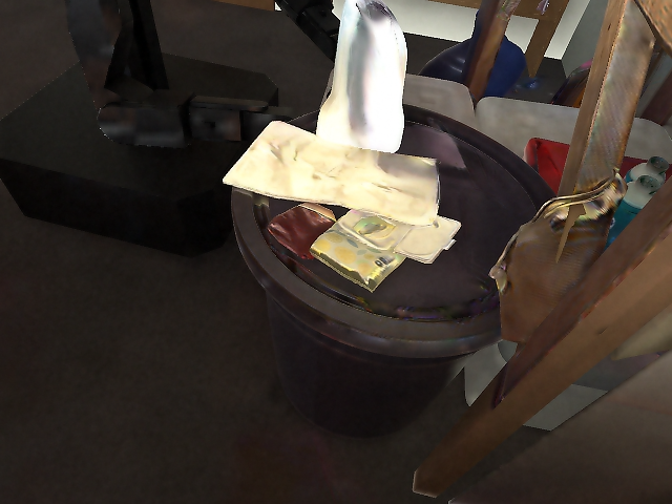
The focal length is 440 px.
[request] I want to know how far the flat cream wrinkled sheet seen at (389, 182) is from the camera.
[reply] 617 mm.
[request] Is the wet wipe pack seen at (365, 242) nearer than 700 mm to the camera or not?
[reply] Yes.
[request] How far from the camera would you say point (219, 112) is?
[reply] 857 mm.
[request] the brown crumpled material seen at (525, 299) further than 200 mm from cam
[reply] Yes.
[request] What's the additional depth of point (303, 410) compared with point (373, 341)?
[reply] 410 mm.
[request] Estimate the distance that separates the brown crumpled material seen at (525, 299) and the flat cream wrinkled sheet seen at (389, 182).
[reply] 241 mm.
